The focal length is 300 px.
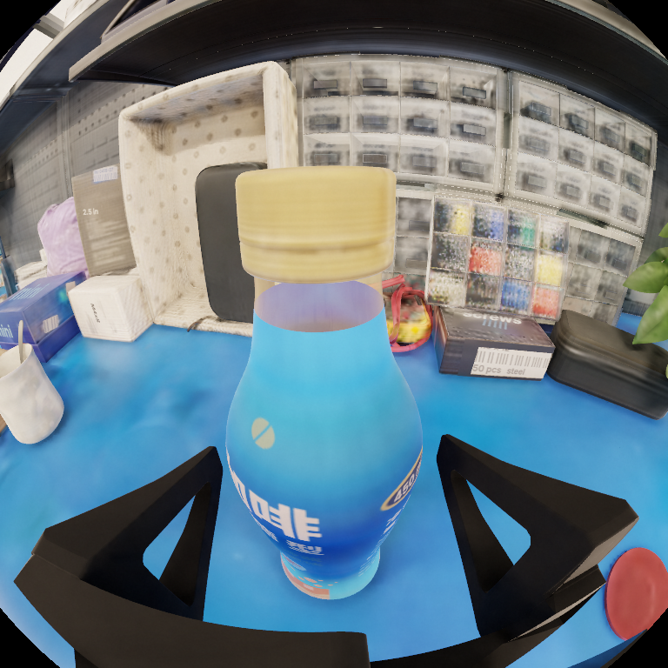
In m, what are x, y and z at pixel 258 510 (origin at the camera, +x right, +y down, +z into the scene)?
(-0.019, 0.045, 0.066)

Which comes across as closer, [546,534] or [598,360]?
[546,534]

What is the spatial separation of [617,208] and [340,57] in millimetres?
441

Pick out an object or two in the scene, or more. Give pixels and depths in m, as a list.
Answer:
- white mug (24, 393): 0.184 m
- grey drawer cabinet (552, 120): 0.240 m
- clear assortment box (497, 255): 0.313 m
- blue drink bottle (293, 463): 0.057 m
- small white box (108, 314): 0.362 m

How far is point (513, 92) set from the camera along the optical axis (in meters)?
0.24

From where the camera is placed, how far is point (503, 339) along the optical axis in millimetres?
294

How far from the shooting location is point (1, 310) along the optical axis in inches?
11.16

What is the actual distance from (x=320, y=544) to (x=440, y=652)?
49 mm

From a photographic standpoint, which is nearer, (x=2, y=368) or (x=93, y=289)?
(x=2, y=368)

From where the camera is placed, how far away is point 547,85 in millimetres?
215

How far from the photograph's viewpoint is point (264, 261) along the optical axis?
0.05m

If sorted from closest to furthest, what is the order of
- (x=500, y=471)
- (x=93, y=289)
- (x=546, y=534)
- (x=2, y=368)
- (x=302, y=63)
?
(x=546, y=534), (x=500, y=471), (x=2, y=368), (x=302, y=63), (x=93, y=289)

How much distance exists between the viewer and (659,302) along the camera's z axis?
0.626 ft

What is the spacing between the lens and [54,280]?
1.262ft

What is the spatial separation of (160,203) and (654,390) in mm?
735

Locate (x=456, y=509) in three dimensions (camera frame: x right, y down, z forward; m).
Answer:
(0.044, 0.063, 0.088)

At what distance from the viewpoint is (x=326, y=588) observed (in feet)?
0.38

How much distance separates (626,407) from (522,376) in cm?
16.5
